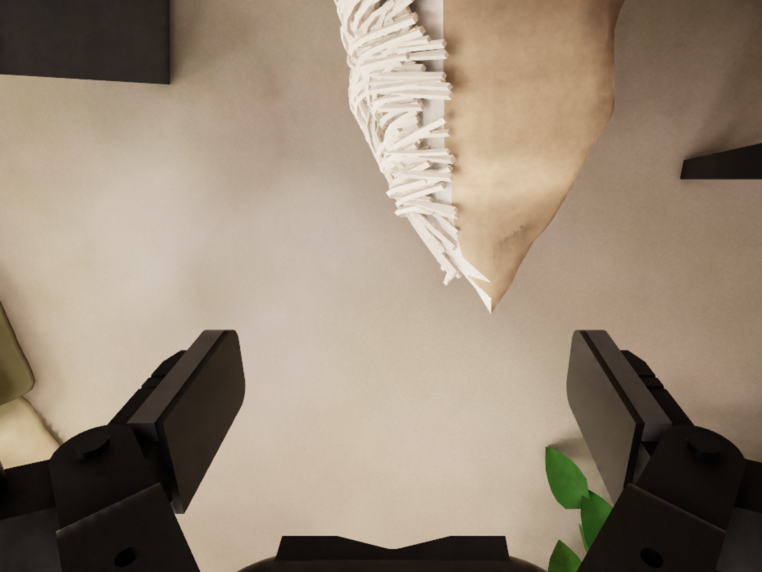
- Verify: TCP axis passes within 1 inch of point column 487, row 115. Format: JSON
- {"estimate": false}
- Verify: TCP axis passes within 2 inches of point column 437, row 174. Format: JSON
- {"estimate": true}
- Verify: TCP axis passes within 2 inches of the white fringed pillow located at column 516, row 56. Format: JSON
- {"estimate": false}
